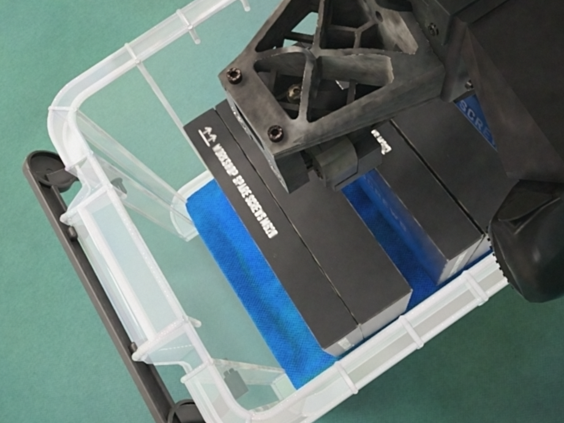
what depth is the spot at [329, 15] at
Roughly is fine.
Its depth is about 20 cm.
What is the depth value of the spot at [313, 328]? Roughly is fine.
I'd say 26 cm.
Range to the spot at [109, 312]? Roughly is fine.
Approximately 23 cm.
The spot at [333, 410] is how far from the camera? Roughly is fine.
I'd say 35 cm.
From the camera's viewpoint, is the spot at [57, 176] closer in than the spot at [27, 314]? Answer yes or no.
Yes
